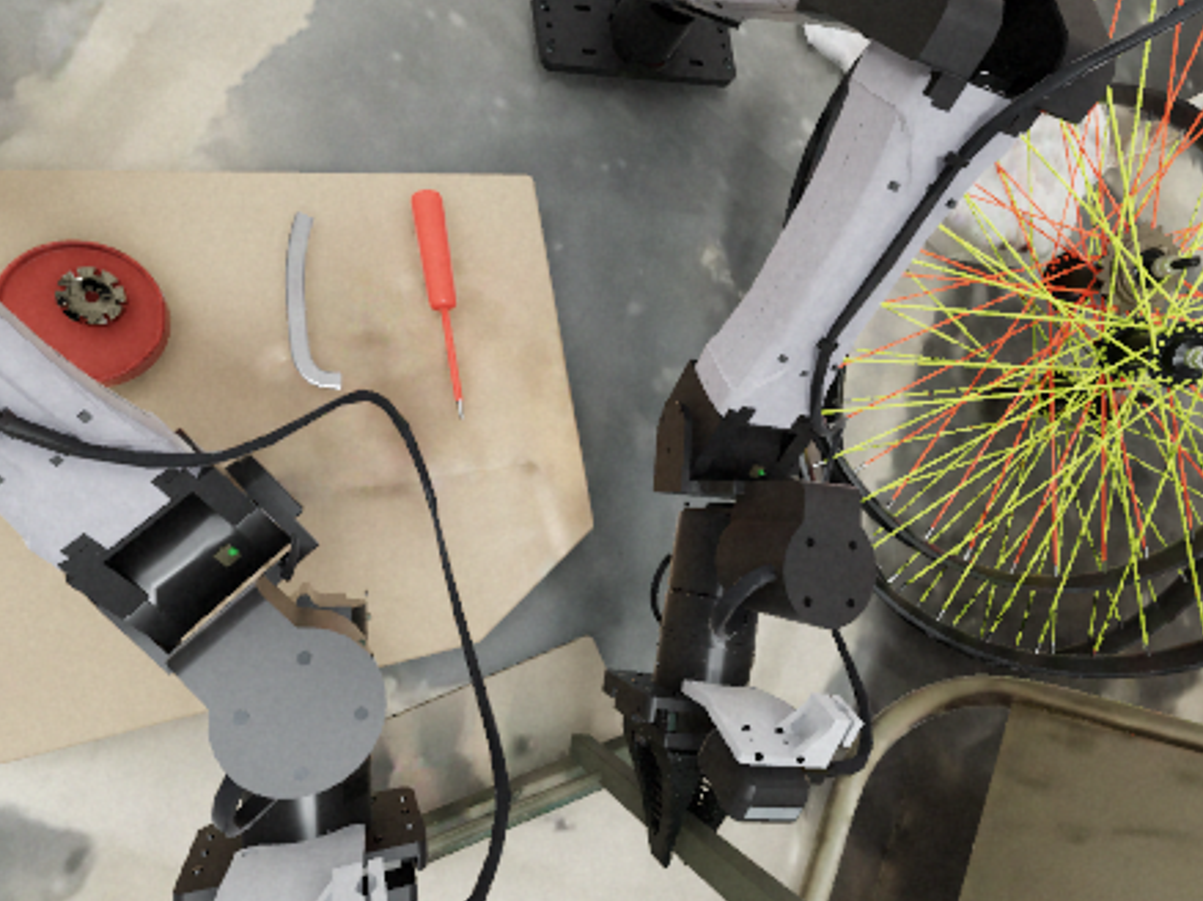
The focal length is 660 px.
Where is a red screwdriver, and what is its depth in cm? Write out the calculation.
Location: (440, 265)
Endpoints: (424, 189), (463, 420)
Size in pixels = √((463 − 424)² + (420 − 189)²) = 234 px
Actual size ≈ 17.5 cm
Distance = focal length × actual size / size in pixels = 660 × 17.5 / 234 = 49.4 cm
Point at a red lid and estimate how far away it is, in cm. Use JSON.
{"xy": [141, 344], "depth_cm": 42.7}
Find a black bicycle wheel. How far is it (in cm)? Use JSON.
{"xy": [1185, 341], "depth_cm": 49.0}
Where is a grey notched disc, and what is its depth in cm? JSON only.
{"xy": [67, 281], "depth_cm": 40.9}
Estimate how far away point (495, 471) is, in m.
0.52
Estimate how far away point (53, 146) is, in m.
0.46
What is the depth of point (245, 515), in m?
0.29
